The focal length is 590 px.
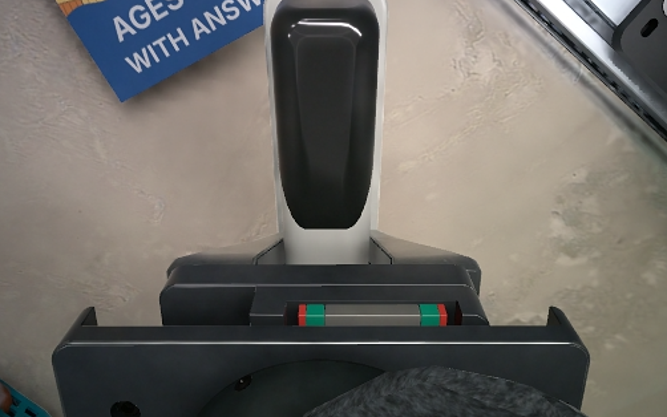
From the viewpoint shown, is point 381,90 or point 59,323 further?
point 59,323

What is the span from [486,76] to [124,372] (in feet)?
0.900

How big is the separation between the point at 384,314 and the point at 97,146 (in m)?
0.262

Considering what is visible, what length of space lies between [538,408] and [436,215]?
29.6 centimetres

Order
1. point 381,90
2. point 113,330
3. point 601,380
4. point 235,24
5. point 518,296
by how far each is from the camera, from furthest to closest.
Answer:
point 601,380
point 518,296
point 235,24
point 381,90
point 113,330

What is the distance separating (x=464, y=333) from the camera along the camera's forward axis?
11.1cm

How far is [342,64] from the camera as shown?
148 millimetres

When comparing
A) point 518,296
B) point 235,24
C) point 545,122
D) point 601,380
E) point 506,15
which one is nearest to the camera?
point 235,24

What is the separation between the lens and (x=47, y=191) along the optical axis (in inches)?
13.26

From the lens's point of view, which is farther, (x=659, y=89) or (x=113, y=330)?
(x=659, y=89)

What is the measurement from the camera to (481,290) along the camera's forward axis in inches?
14.82

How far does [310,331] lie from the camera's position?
0.368ft

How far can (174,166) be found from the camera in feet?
1.106

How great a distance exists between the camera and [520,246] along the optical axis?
368mm

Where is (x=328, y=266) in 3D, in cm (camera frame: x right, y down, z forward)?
(-0.1, 1.3, 13.3)

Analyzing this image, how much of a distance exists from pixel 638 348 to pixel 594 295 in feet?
0.179

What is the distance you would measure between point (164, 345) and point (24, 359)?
31.5 centimetres

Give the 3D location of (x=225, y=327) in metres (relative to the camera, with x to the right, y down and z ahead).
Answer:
(-0.021, 0.023, 0.113)

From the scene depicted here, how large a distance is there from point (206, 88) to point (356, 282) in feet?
0.743

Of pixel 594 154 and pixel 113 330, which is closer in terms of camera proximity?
pixel 113 330

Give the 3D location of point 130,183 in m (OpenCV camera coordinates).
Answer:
(-0.116, -0.014, 0.339)

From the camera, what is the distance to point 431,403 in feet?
0.236

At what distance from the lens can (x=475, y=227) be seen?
362 millimetres
